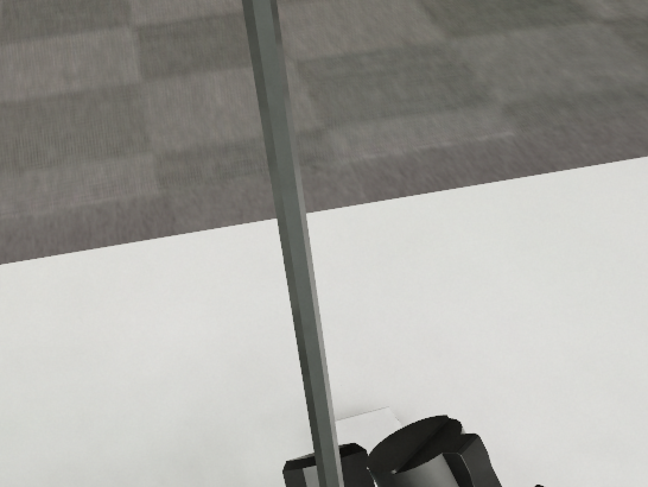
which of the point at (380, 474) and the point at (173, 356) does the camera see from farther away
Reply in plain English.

The point at (173, 356) is deeper.

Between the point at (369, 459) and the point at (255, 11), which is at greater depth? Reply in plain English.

The point at (369, 459), by depth.

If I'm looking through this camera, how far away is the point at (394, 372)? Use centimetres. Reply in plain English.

I'd say 105.8 centimeters.

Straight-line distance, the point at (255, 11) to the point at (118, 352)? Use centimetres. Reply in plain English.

I get 94.7 centimeters.

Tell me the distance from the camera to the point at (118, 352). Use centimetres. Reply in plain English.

Close to 110.2 centimeters.

